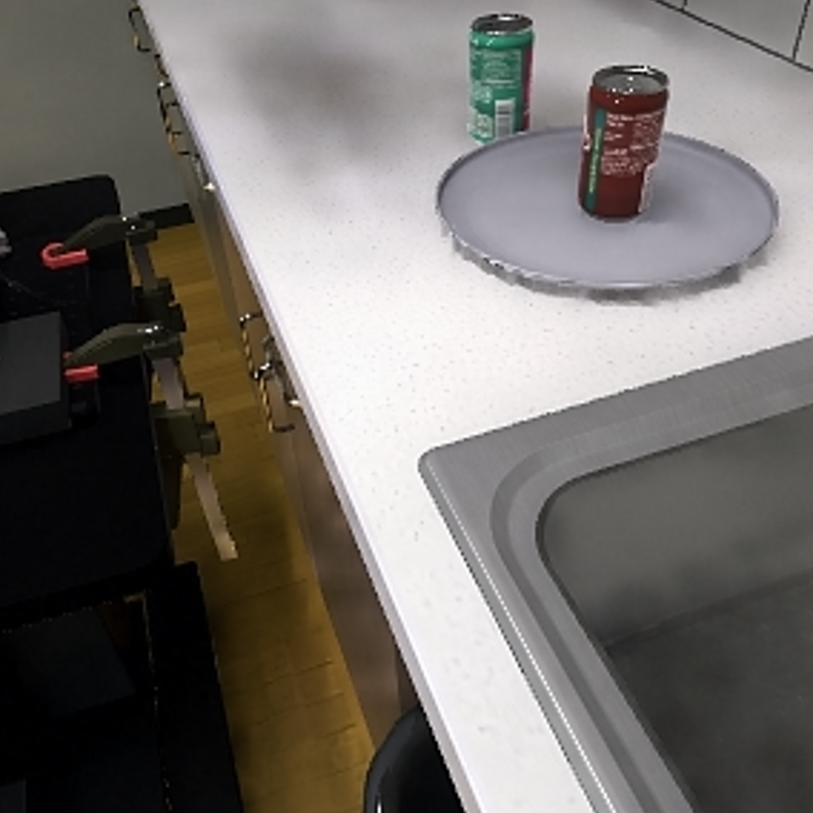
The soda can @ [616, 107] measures 55 mm across.
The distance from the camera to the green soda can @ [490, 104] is 729 mm.
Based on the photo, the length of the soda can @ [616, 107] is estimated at 114 mm.
